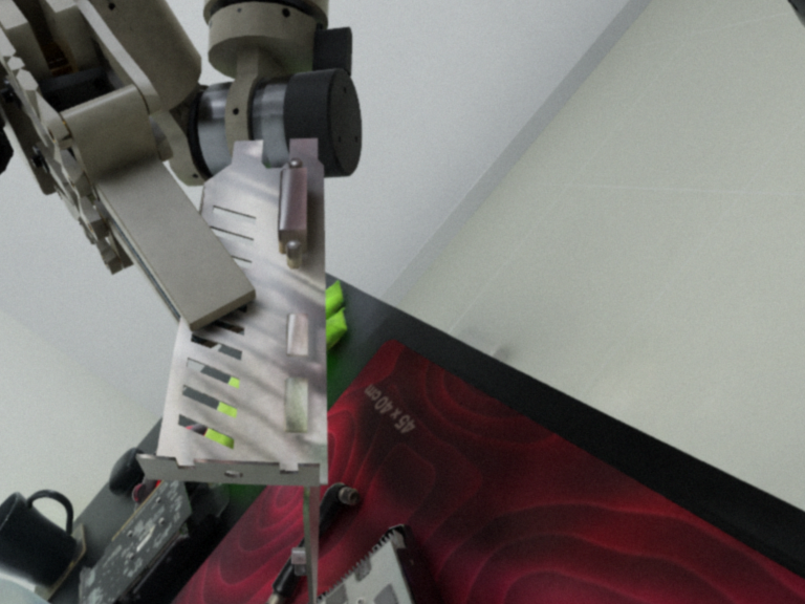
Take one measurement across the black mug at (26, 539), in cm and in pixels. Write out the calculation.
Actual size ≈ 11.0 cm
Edges: (14, 577), (42, 489)
Size in pixels = √((42 − 14)² + (577 − 489)²) = 92 px
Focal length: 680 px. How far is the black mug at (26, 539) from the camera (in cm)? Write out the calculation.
Depth = focal length × actual size ÷ size in pixels = 680 × 11.0 ÷ 92 = 81.3 cm
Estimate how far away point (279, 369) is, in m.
0.18
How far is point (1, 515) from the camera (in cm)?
88.6
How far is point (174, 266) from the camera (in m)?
0.19
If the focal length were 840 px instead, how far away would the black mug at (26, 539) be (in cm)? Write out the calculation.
Depth = focal length × actual size ÷ size in pixels = 840 × 11.0 ÷ 92 = 100.4 cm
